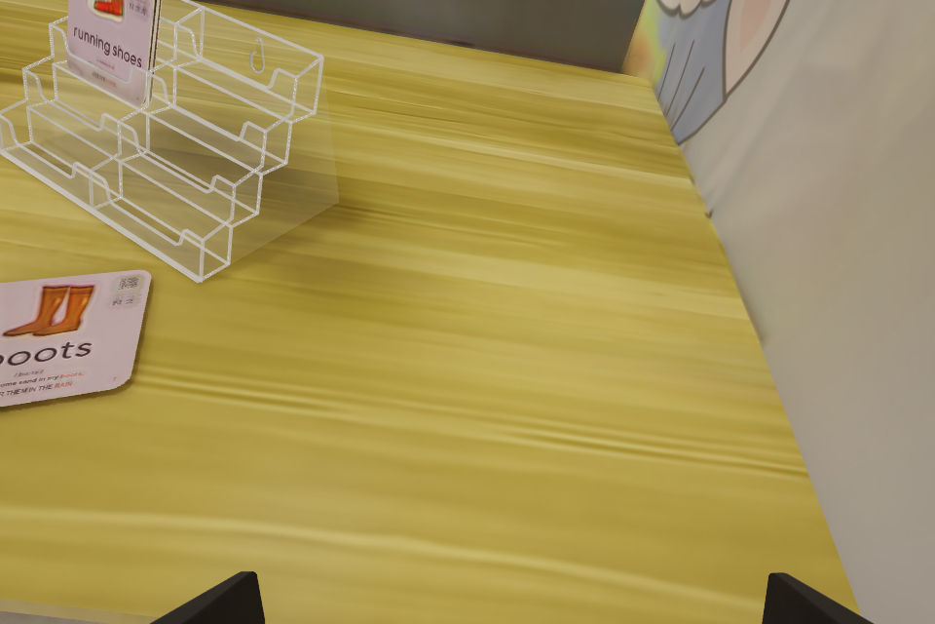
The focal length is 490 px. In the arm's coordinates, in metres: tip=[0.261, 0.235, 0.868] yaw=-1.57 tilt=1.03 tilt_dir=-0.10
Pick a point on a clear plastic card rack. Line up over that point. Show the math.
Clear plastic card rack: pixel (249, 174)
Spot straight below the gripper: below the image
Gap right in the image ≈ -0.133 m
Gap up in the image ≈ 0.206 m
Image right, in the arm's axes = (cos(yaw), sin(yaw)) = (cos(-1.57), sin(-1.57)) = (0.001, -1.000)
Image up, in the arm's axes = (-sin(yaw), cos(yaw)) = (1.000, 0.001)
Move = gap right * image right + gap up * image up = -0.133 * (0.001, -1.000) + 0.206 * (1.000, 0.001) = (0.206, 0.133) m
Goal = tip + move = (0.261, 0.235) + (0.206, 0.133) = (0.467, 0.368) m
Length of the move = sqrt(0.206^2 + 0.133^2) = 0.245 m
Lined up to begin with (within 0.02 m)? 0.245 >= 0.02, so no
